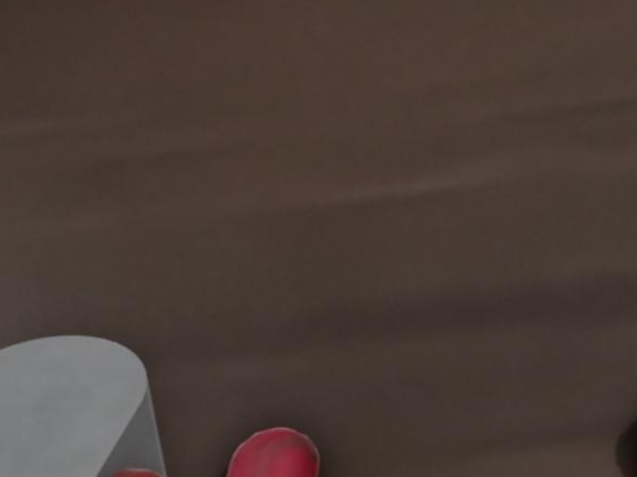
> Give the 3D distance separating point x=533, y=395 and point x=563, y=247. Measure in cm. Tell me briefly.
Close to 2.1 cm.
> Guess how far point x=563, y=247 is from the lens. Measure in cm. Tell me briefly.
15.7 cm from the camera.
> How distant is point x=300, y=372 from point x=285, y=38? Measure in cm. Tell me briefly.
Roughly 5.5 cm in a straight line.
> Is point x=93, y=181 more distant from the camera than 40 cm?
No
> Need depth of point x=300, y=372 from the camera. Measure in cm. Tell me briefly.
15.3 cm from the camera.
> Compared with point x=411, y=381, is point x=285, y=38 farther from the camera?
Yes
